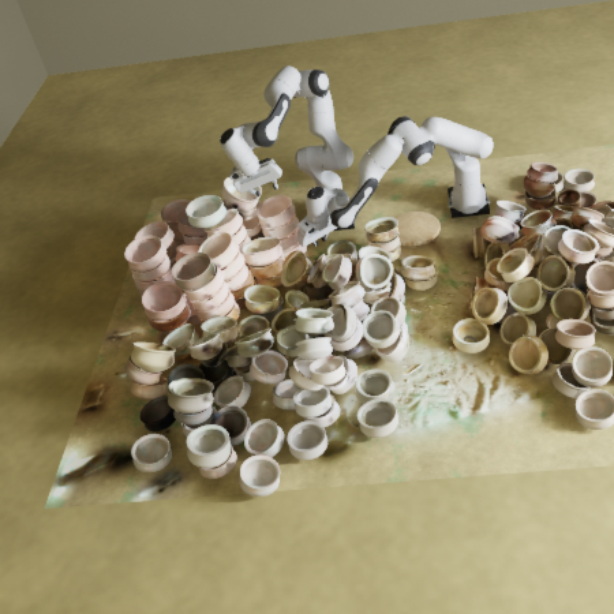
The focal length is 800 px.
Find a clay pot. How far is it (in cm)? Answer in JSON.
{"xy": [603, 273], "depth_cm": 278.4}
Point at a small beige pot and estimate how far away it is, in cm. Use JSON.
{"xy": [416, 264], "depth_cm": 325.4}
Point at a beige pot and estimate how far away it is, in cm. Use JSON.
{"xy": [485, 302], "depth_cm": 299.6}
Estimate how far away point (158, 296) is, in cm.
308.3
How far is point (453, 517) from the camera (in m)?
2.426
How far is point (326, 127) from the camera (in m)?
3.377
